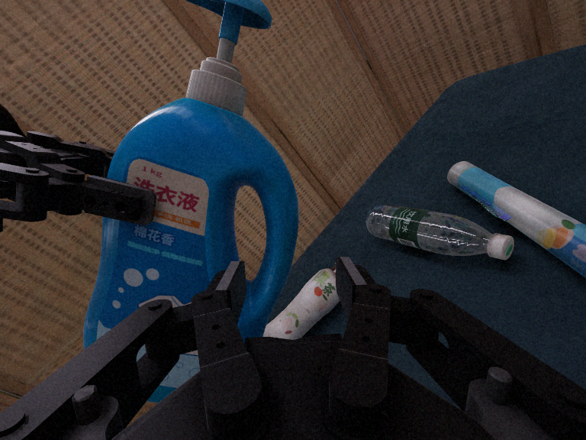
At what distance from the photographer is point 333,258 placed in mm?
589

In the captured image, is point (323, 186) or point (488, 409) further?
point (323, 186)

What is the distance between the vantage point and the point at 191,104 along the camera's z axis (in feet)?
0.527

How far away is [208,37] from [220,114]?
719 mm

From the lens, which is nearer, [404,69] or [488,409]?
[488,409]

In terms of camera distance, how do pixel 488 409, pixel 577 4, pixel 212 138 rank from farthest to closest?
pixel 577 4
pixel 212 138
pixel 488 409

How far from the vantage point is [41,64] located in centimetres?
58.4

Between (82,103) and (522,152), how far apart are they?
91.5 cm

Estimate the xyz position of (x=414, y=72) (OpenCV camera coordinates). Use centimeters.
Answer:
(44.2, -53.6, 98.0)

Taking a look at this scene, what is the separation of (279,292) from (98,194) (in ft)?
0.435

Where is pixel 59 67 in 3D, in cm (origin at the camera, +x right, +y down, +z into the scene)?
(-51.7, -33.7, 59.9)

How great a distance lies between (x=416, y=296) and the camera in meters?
0.106

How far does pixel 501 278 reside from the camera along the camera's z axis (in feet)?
1.163

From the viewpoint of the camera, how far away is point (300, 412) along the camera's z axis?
6.1 cm

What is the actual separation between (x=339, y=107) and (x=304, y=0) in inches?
13.78

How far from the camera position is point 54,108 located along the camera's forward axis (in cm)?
60.6

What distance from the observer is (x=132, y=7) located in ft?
2.097
